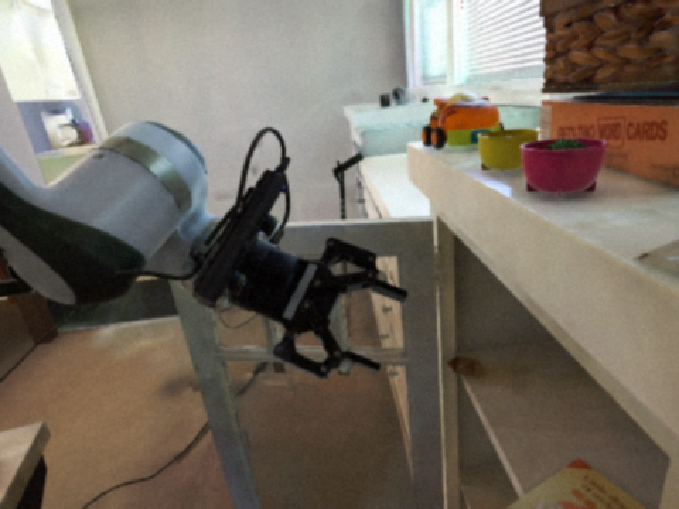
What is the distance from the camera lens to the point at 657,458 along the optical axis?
52.2 cm

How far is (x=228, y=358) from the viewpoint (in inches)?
32.88

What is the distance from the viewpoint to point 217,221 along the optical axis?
18.00 inches

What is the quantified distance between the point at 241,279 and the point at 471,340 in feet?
1.750

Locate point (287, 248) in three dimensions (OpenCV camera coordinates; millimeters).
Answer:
(-86, -10, 717)

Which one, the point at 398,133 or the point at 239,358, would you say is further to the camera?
the point at 398,133

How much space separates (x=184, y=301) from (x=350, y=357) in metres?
0.489

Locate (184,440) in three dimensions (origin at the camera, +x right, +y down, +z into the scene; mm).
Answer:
(-581, 700, 1627)

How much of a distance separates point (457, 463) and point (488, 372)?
25.5 centimetres

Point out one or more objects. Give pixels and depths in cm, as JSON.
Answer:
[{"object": "orange toy car", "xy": [456, 115], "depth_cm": 54.7}, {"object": "pink bowl", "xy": [535, 163], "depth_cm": 29.9}]

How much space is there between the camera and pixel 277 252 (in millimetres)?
448

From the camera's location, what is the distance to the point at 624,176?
13.39 inches

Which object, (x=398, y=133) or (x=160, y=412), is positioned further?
(x=398, y=133)

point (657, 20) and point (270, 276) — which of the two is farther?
point (270, 276)

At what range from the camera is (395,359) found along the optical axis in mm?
750

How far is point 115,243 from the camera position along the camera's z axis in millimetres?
338

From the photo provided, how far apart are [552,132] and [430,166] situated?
146mm

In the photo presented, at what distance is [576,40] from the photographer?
1.283 ft
